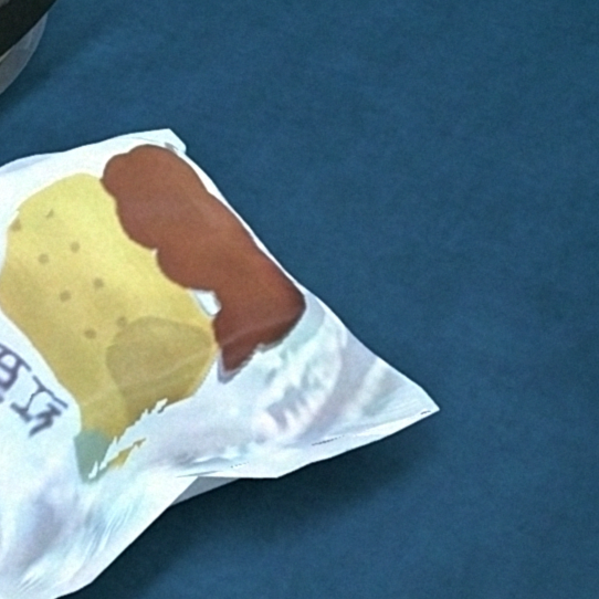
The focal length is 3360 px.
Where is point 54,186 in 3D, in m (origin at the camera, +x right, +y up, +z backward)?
(-0.043, 0.020, -0.596)

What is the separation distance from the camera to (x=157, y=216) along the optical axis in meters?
0.594

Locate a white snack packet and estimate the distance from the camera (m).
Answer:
[174,381], 0.565 m

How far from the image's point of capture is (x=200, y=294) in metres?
0.578

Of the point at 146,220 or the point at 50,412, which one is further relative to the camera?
the point at 146,220

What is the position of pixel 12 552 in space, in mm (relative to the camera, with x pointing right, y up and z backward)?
(-47, -41, -547)

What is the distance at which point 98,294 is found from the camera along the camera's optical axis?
1.892ft

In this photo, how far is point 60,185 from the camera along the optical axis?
596mm

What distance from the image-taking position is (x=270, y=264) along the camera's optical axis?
58.8 cm

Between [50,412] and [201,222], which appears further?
[201,222]

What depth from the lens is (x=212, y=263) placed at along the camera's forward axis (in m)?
0.585

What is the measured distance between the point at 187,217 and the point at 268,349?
1.38 inches

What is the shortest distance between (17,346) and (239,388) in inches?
1.51

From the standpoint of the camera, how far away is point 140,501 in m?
0.563

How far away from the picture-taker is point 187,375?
566 mm
